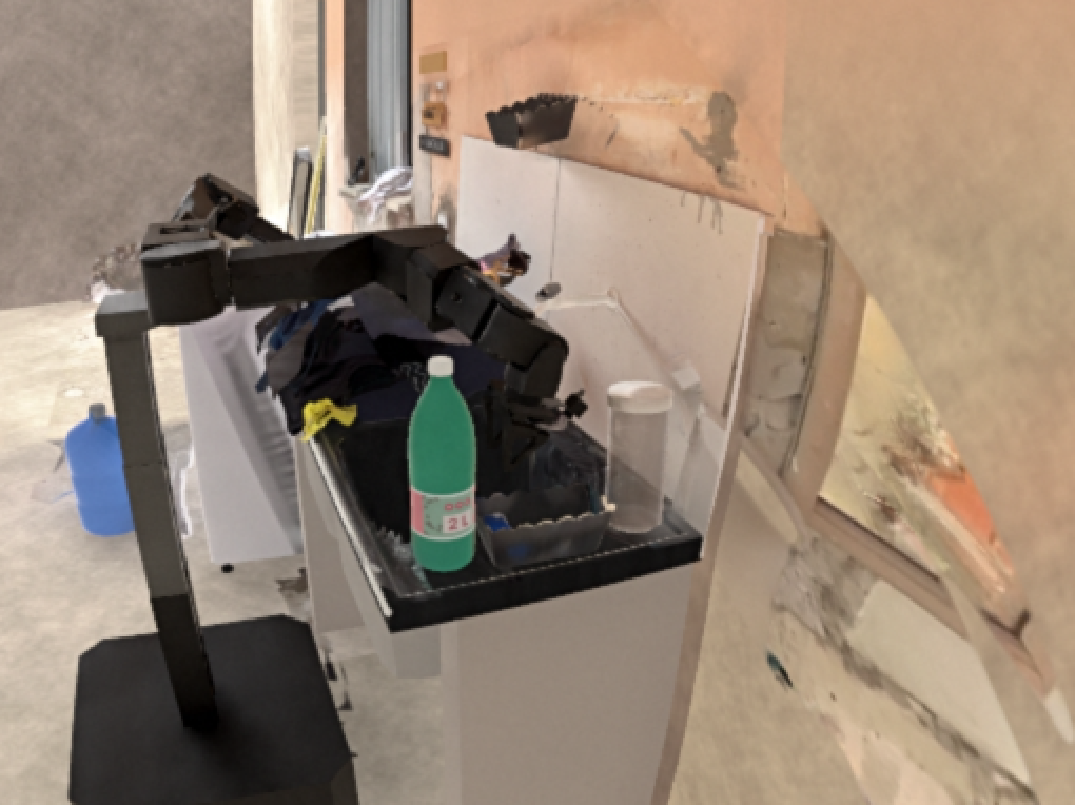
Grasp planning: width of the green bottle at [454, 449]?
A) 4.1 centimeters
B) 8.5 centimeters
B) 8.5 centimeters
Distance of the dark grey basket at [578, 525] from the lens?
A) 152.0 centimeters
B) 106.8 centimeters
B) 106.8 centimeters
